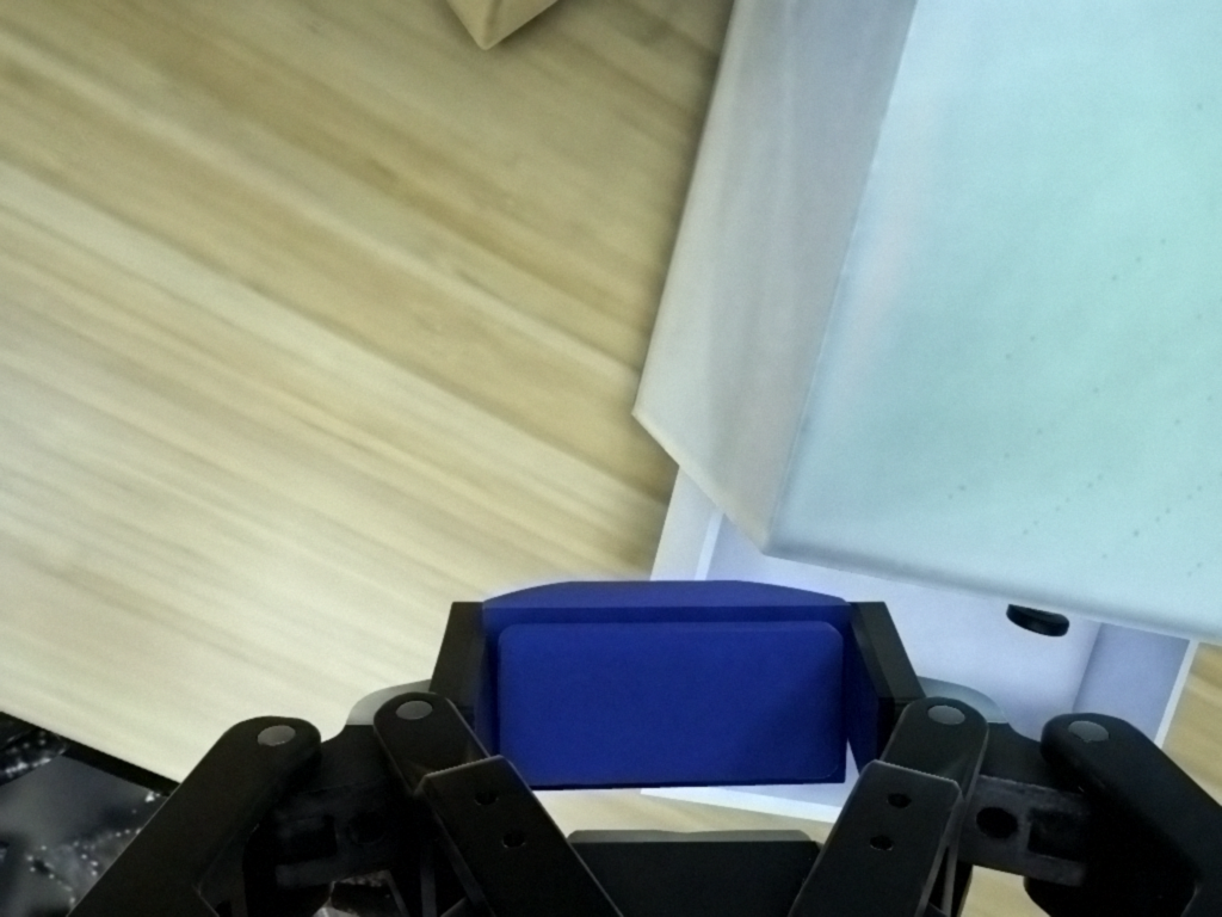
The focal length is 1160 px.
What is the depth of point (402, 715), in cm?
16.4
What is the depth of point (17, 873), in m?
0.536
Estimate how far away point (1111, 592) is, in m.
0.255
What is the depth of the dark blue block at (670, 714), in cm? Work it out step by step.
Real span ≈ 3.7 cm
Endpoints: (667, 580), (672, 787)
Apparent span = sqrt((672 - 667)^2 + (787 - 580)^2) = 207 px
Depth = focal length * real span / apparent span = 1160 * 3.7 / 207 = 20.7 cm
